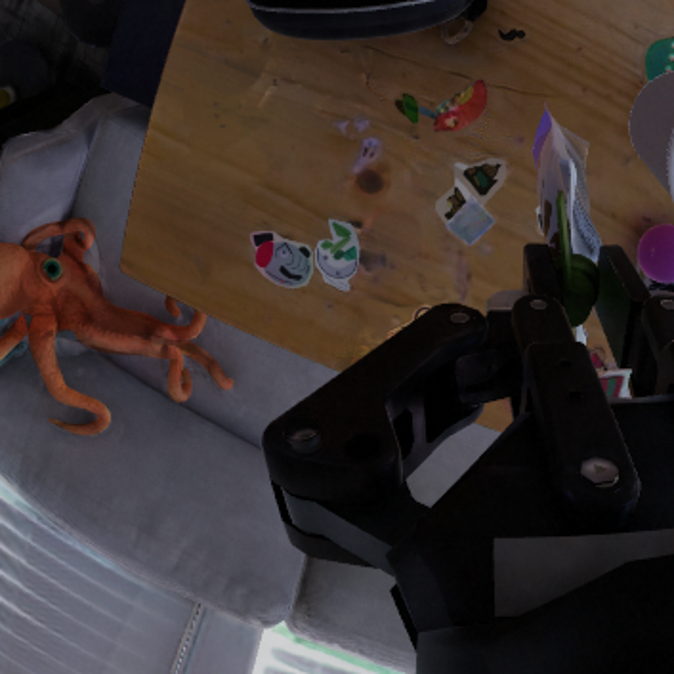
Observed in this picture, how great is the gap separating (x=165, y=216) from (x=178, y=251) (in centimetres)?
3.4

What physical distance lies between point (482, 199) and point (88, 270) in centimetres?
93.2

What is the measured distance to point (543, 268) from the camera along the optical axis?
0.141 m

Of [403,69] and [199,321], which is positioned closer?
[403,69]

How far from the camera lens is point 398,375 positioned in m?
0.104

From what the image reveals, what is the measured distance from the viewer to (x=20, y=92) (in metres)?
1.405

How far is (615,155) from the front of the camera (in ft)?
1.243

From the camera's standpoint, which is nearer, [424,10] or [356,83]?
[424,10]

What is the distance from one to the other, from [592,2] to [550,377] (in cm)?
36.9

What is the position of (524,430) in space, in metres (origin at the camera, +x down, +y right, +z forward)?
(0.016, 0.031, 0.090)

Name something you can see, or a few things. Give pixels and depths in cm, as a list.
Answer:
- purple ball [667,258]: 36.8 cm

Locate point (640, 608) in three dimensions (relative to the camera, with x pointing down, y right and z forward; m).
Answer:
(0.024, 0.023, 0.038)

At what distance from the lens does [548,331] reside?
0.110m

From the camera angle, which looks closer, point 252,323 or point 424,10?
point 424,10

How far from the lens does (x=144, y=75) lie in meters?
0.961

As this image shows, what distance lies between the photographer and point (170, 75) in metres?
0.424

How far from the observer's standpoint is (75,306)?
1.052 metres

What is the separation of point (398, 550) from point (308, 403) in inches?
1.28
